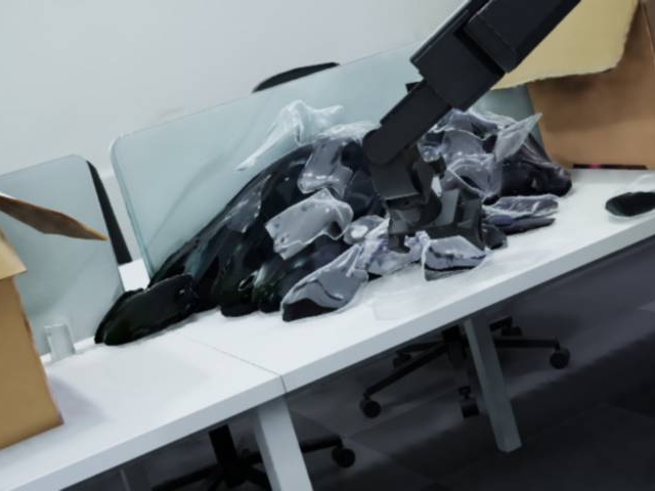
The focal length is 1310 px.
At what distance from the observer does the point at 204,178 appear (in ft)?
7.39

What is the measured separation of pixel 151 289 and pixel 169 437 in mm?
542

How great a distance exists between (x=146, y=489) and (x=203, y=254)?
0.81 m

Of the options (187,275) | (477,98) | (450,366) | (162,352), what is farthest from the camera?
(450,366)

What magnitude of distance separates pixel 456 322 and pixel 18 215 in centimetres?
86.1

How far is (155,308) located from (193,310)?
0.06m

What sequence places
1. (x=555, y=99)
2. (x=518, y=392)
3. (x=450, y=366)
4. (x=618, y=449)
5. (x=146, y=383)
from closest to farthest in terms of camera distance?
(x=146, y=383)
(x=555, y=99)
(x=618, y=449)
(x=518, y=392)
(x=450, y=366)

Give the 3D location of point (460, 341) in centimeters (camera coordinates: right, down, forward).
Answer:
(37.7, 27.3, 372.1)

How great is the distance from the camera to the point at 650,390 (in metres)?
3.31

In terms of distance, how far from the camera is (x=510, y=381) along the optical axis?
12.025ft

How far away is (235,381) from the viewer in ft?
5.73

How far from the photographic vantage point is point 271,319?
2.01 metres

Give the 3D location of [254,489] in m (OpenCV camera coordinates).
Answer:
(-0.192, 0.639, 3.424)

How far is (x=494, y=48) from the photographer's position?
66.23 inches

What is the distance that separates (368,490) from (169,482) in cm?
52.6

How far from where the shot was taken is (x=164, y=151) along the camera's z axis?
2.22m

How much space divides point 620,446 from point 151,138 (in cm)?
142.9

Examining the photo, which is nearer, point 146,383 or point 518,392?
point 146,383

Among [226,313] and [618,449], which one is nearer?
[226,313]

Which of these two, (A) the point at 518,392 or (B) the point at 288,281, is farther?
(A) the point at 518,392

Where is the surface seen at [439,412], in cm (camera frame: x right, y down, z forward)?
(30.7, 45.9, 358.2)

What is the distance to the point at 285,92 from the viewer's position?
2304 millimetres

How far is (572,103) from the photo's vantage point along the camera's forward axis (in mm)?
2397
